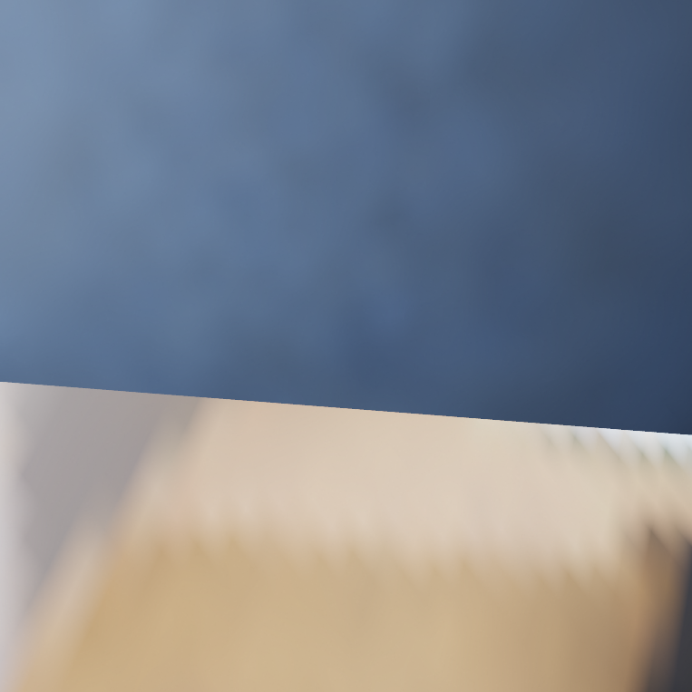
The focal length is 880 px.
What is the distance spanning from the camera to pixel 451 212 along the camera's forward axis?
1.66 metres

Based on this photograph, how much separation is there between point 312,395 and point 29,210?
682 millimetres

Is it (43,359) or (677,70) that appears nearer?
(677,70)

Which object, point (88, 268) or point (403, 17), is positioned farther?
point (88, 268)

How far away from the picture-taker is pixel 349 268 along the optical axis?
1721 millimetres

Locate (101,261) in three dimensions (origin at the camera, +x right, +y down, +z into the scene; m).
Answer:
(-0.495, -0.172, 1.799)

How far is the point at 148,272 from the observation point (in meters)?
1.79

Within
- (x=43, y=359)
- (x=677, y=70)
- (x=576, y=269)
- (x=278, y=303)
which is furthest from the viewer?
(x=43, y=359)

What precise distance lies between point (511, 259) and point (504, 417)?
1.049ft

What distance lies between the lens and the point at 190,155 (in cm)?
170.9

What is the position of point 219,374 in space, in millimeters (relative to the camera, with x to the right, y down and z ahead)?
(-260, 57, 1825)

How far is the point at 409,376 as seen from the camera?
5.782ft

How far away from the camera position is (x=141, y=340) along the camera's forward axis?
183.2 centimetres

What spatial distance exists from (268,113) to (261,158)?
8.5cm

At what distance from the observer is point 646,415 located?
170.8 cm

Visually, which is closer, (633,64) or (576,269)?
(633,64)

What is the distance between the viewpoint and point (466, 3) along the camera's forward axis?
5.091 ft

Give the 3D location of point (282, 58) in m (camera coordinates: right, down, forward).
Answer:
(-0.119, -0.539, 1.631)

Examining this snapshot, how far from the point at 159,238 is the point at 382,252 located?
0.45m

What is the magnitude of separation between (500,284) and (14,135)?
39.49 inches

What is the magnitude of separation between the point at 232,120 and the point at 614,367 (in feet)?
2.88

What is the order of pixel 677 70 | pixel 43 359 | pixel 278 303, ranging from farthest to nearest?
1. pixel 43 359
2. pixel 278 303
3. pixel 677 70

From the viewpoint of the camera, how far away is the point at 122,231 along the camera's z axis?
177.4 cm
